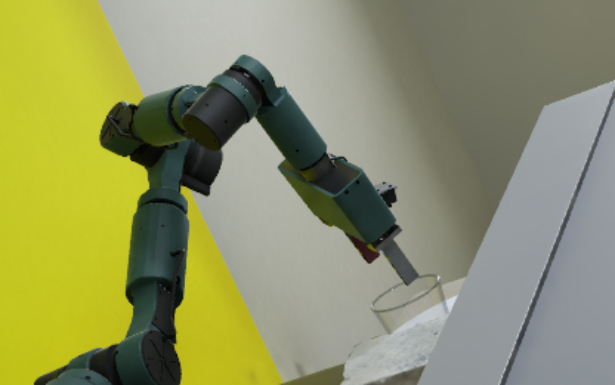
When you look at this photo, can you tell me which of the two, the spot at 541,191 or the spot at 141,49, is positioned farther away from the camera that took it?
the spot at 141,49
Need depth of the spot at 252,233 from the camera. (in feet)
15.1 ft
Would you say the spot at 170,240 or the spot at 590,330 is farther from the camera?
the spot at 170,240
Let me check the distance from the spot at 541,191 to the spot at 252,233. (in feet)
9.2 ft
What distance separates the spot at 590,330 from the spot at 391,193 in feet?
4.6 ft
Tell me the distance from the camera to the spot at 386,185. (in feet)
9.6 ft
